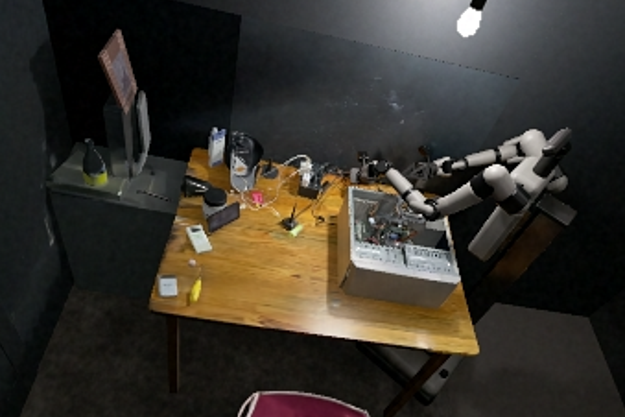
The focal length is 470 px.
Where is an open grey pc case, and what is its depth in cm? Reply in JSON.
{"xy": [417, 262], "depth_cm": 177.4}
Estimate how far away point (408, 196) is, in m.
1.847
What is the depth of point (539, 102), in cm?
194.0
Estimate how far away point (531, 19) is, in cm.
169.2
